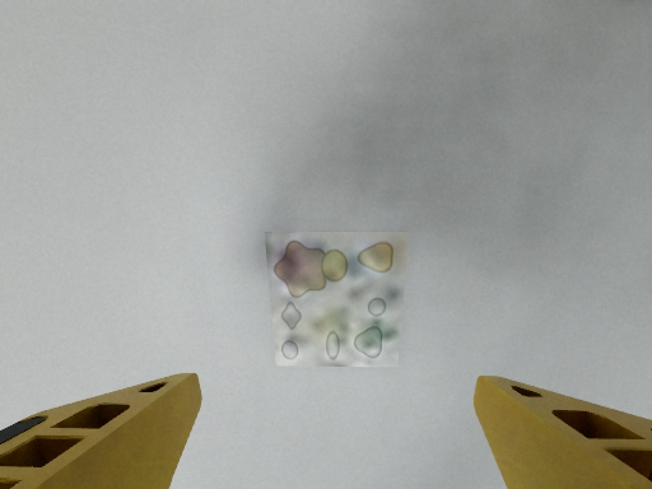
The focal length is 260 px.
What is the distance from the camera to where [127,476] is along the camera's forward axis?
6.1 cm

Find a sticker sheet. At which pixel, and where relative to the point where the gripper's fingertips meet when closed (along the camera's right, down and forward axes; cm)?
(347,296), offset (0.8, -2.2, 4.5)

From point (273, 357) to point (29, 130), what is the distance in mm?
158

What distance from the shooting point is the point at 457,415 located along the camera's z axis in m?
0.158

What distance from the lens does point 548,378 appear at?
0.485 feet

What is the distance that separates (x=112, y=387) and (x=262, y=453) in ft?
0.342

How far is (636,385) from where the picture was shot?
0.484ft

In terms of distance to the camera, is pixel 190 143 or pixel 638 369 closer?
pixel 190 143

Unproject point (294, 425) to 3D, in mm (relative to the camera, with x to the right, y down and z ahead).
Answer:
(-20, 115, 165)

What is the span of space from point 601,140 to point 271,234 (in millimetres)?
149

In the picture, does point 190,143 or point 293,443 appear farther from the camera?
point 293,443

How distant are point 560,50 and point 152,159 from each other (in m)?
0.176

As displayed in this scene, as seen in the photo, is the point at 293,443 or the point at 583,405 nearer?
the point at 583,405

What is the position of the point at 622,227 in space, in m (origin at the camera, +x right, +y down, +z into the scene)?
(0.138, -0.008, 0.121)

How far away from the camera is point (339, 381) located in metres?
0.153

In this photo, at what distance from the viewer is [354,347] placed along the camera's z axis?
0.467ft

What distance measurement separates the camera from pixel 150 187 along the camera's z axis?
4.80 inches

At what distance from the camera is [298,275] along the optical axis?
13.1 centimetres
